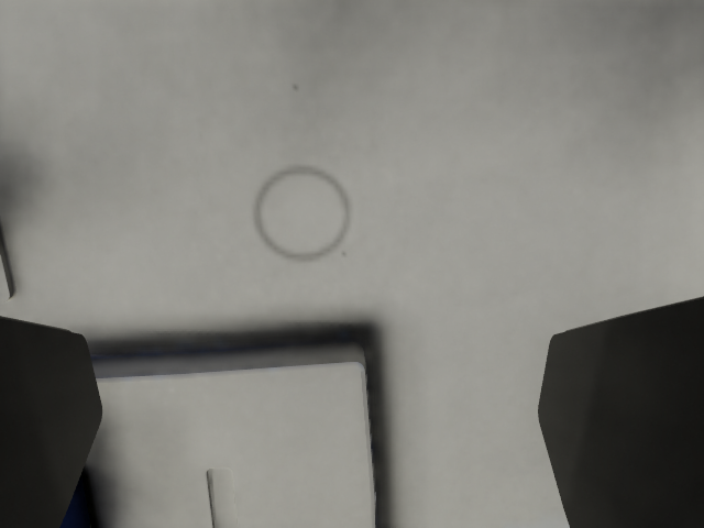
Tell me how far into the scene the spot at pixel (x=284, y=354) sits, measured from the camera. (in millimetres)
about 127 mm
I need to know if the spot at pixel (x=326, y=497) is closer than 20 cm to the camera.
yes
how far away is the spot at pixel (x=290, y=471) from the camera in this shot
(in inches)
about 5.1 in
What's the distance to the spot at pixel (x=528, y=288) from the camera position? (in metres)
about 0.130 m
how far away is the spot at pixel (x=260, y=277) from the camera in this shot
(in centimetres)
about 12.8 cm
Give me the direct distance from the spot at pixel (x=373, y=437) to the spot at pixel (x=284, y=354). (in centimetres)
about 2.4 cm
